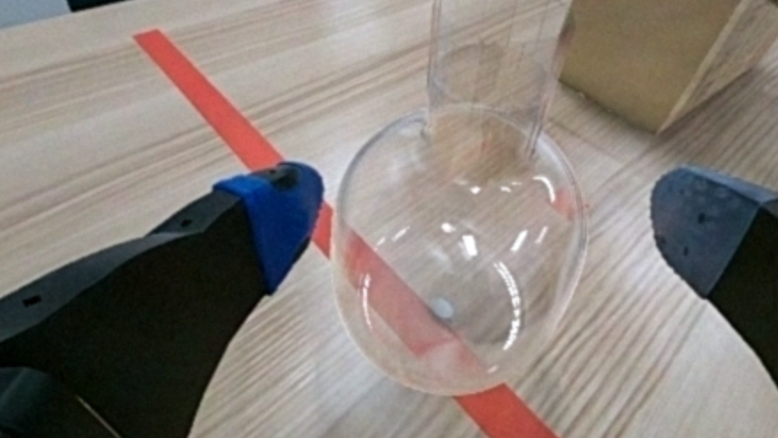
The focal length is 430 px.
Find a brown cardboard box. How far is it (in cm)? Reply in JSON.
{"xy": [645, 62], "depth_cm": 27.6}
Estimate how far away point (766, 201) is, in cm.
8.7
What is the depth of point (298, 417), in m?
0.16
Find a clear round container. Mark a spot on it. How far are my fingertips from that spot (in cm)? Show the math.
Where the fingertips would meet: at (485, 165), depth ≈ 12.1 cm
Clear round container: at (493, 270), depth ≈ 11.3 cm
Ahead = object depth - fingertip depth = 11.3 - 12.1 = -0.8 cm
Right of the fingertips ≈ 0.2 cm
Down from the fingertips ≈ 2.8 cm
Distance = √(ahead² + right² + down²) = √((-0.8)² + 0.2² + 2.8²) = 2.9 cm
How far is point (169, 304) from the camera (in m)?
0.07
